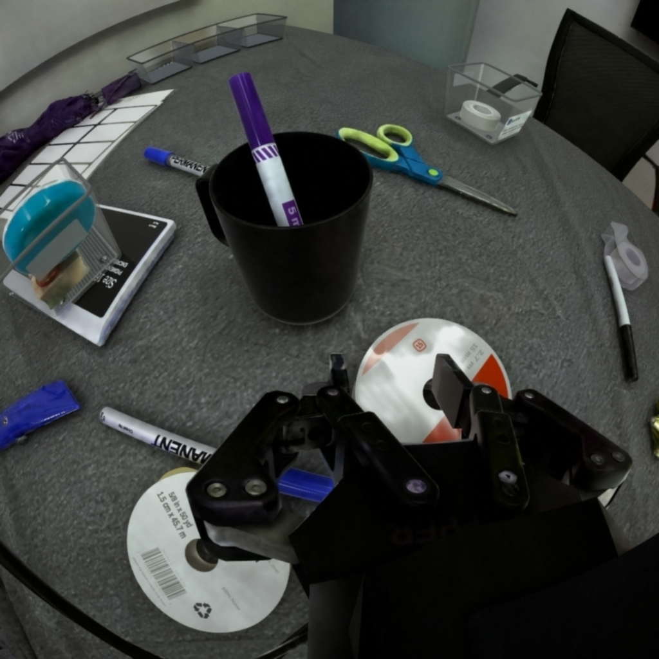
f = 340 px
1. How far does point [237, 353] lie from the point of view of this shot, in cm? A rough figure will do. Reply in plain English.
The range from the camera to point [237, 353] is 22 cm.
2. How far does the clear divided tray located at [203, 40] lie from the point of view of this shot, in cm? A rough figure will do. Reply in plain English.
The range from the camera to the clear divided tray located at [203, 40] is 44 cm.
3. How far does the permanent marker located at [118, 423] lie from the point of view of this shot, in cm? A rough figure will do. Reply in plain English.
The range from the camera to the permanent marker located at [118, 423] is 19 cm.
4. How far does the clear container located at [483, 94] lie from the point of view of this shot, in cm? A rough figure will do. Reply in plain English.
The range from the camera to the clear container located at [483, 94] is 29 cm.
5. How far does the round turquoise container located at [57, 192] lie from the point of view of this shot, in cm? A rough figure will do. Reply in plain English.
The range from the camera to the round turquoise container located at [57, 192] is 15 cm.
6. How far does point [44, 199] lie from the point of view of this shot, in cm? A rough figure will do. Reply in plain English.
The range from the camera to point [44, 199] is 15 cm.
